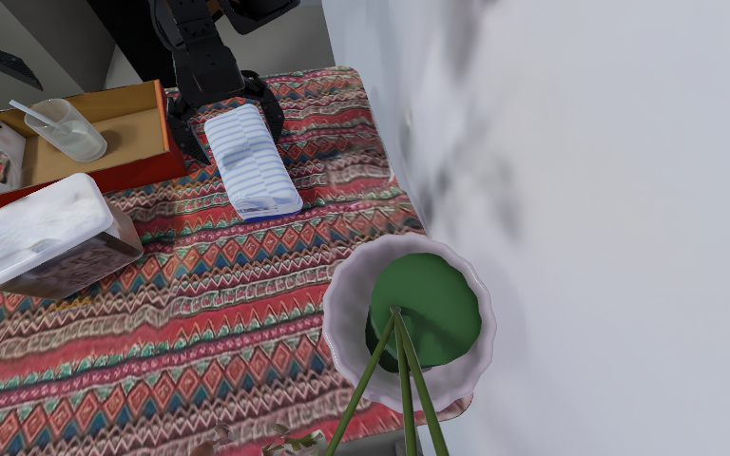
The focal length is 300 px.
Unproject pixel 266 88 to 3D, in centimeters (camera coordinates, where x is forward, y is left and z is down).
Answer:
(45.3, 14.7, -20.8)

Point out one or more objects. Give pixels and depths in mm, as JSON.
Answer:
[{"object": "blue white tissue pack", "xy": [234, 139], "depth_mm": 561}, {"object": "artificial flowers", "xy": [438, 315], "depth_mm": 257}, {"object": "container", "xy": [106, 260], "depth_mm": 486}, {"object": "clear cup", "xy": [67, 132], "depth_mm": 555}]

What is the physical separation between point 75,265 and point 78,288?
68 millimetres

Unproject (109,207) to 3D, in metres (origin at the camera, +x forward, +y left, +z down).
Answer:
(0.502, 0.422, -0.034)

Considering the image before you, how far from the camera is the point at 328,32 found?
82.14 inches

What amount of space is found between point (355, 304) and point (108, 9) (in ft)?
3.640

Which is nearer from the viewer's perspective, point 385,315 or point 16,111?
point 385,315

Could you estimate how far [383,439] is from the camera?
1037mm

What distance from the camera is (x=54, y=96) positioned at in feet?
5.311

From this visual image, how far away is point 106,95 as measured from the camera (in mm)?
638

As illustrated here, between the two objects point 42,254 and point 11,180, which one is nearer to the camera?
point 42,254

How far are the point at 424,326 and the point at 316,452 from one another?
118mm

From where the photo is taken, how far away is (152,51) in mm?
962

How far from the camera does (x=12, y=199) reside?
1.724ft

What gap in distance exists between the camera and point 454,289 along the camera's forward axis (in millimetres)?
268

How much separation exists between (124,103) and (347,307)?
714 mm

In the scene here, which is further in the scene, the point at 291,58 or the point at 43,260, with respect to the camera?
the point at 291,58

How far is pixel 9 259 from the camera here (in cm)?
40.3
